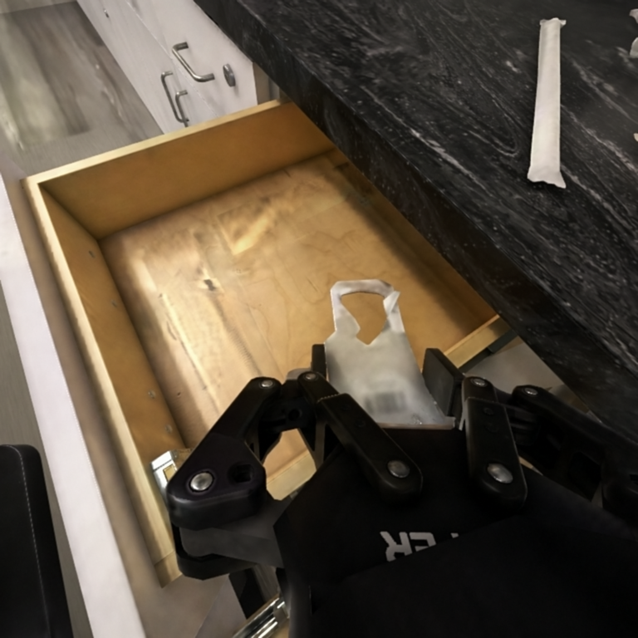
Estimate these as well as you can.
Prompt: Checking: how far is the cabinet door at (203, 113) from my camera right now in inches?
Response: The depth at the cabinet door at (203, 113) is 22.9 inches.

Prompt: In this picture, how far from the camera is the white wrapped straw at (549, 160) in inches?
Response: In camera coordinates, the white wrapped straw at (549, 160) has a depth of 7.1 inches.

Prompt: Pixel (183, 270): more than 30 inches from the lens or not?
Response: No

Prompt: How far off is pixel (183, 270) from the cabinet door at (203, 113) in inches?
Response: The distance of the cabinet door at (203, 113) from pixel (183, 270) is about 18.1 inches.

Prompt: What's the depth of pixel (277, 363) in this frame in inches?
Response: The z-distance from the camera to pixel (277, 363) is 11.1 inches.

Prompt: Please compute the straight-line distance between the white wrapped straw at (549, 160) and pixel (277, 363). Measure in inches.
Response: The distance of the white wrapped straw at (549, 160) from pixel (277, 363) is about 10.2 inches.

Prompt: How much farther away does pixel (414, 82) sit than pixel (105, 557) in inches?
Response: Depth-wise, pixel (414, 82) exceeds pixel (105, 557) by 3.6 inches.

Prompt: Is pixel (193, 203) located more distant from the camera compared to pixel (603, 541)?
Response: Yes

